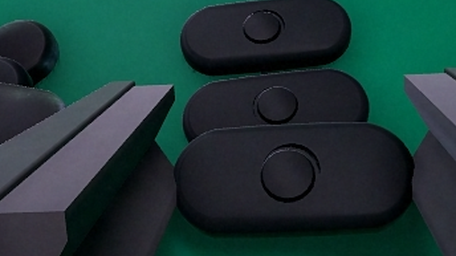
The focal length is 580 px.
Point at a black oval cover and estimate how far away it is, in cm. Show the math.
Pixel: (381, 192)
Edge pixels: (176, 185), (413, 175)
Apparent span = √((413 - 176)² + (185 - 175)²) = 237 px
Actual span ≈ 4.3 cm
Depth = focal length × actual span / apparent span = 580 × 4.3 / 237 = 10.5 cm
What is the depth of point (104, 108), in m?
0.09
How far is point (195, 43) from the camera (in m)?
0.15
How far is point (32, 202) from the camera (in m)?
0.06
